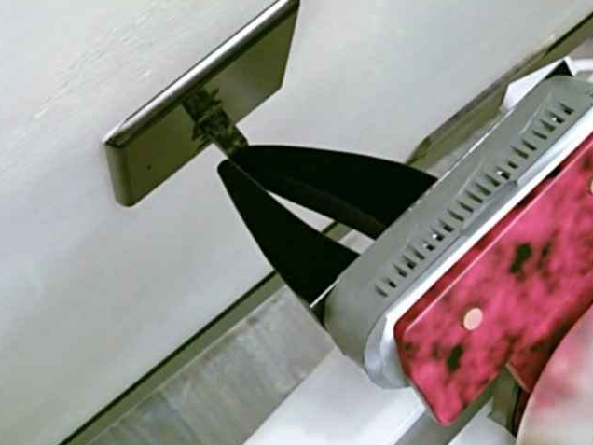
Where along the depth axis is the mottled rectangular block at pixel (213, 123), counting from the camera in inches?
25.0 inches
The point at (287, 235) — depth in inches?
23.4 inches
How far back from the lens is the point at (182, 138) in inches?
25.3 inches
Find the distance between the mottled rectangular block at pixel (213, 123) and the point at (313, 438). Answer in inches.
5.5 inches
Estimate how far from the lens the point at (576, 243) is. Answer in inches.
19.0 inches
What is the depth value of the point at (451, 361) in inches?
18.6 inches
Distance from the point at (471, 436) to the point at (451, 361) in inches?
1.5 inches
